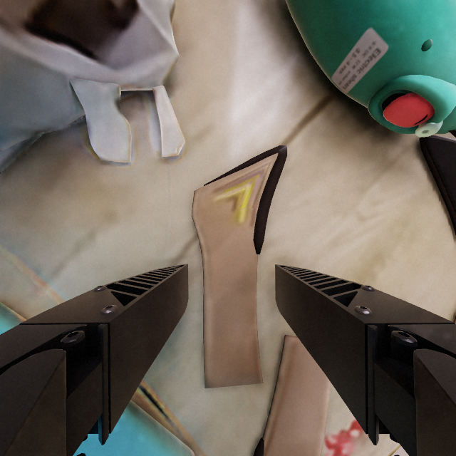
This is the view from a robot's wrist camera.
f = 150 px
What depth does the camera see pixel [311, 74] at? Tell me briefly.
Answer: Roughly 11 centimeters from the viewpoint.
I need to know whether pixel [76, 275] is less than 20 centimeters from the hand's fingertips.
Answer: yes
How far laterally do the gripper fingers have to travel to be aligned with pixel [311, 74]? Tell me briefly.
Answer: Around 6 centimeters to the right.
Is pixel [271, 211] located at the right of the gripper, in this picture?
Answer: yes
